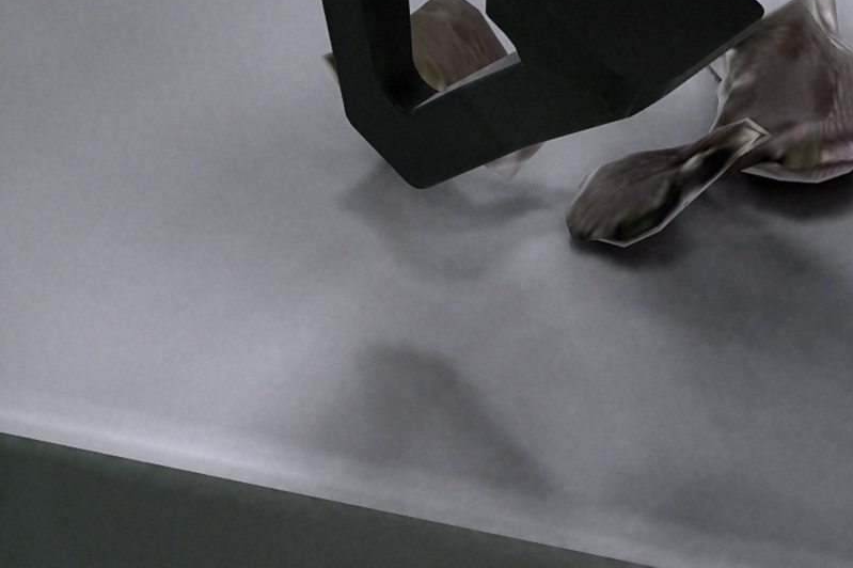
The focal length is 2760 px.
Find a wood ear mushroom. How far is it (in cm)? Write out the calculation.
Location: (607, 192)
Edge pixels: (568, 227), (770, 133)
Apparent size = √((770 − 568)² + (227 − 133)²) = 223 px
Actual size ≈ 3.0 cm
Distance = focal length × actual size ÷ apparent size = 2760 × 3.0 ÷ 223 = 37.1 cm
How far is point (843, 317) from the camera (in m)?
0.358
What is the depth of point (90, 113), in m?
0.399
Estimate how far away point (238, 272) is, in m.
0.369
